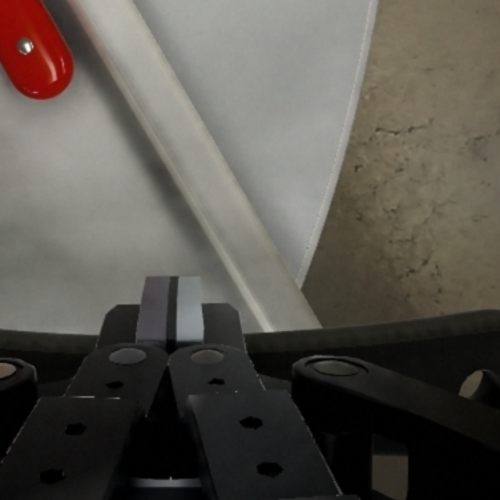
What's the depth of the red handled knife in this frame? ~0.223 metres
How far forward, along the gripper's axis, is point 63,51 from the tips of the jaws? ~0.075 metres
Relative to my gripper, is the red handled knife on the left or the right? Left
Determine the left-right offset of point 63,51 from the fingertips. 0.032 metres to the left
Which one, up or down in the camera frame, makes the tool point straight at the red handled knife? Up
In the wrist image, what vertical offset does point 63,51 have from the end effector's pointing axis? 0.051 metres up
